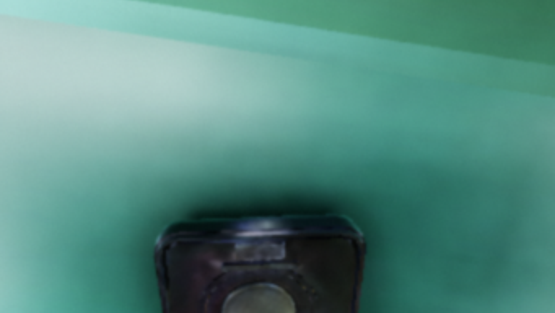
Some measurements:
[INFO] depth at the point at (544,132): 9.1cm.
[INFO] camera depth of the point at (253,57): 7.8cm.
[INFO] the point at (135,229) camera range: 8.9cm.
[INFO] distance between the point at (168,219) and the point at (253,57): 4.2cm.
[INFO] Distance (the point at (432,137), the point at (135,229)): 7.0cm.
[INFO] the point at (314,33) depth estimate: 7.8cm.
